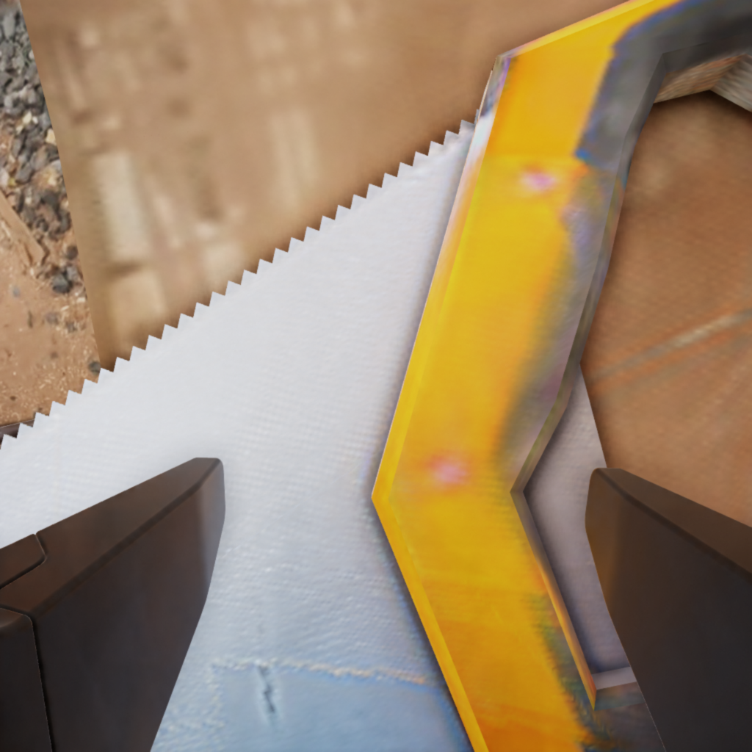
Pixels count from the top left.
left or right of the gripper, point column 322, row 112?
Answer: Left.
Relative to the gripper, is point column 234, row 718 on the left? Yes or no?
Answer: Yes.
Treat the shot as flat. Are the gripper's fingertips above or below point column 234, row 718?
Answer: Above.
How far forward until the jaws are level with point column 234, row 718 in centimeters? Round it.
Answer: 1 cm.
